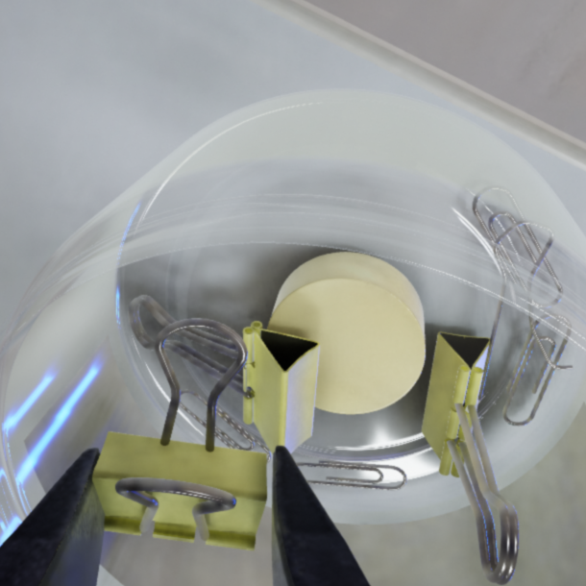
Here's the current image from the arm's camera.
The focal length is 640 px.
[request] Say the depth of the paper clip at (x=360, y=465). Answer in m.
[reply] approx. 0.159 m
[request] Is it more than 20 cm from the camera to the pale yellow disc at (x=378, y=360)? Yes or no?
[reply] no
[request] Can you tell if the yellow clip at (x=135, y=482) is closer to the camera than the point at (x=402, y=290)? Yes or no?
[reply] yes
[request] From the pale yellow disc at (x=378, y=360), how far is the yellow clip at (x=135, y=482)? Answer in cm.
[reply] approx. 6.6 cm
